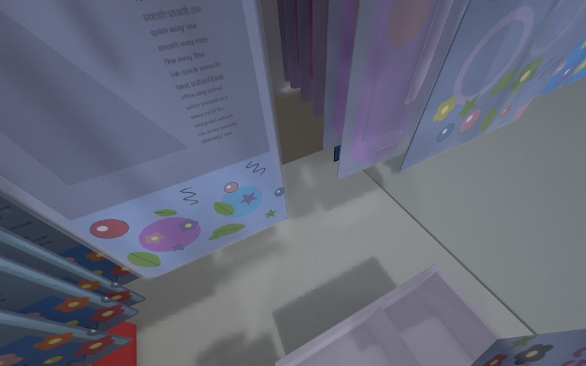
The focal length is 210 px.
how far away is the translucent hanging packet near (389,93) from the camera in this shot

3.0 in

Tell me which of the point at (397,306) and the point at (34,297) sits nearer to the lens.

the point at (34,297)

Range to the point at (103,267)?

4.9 in

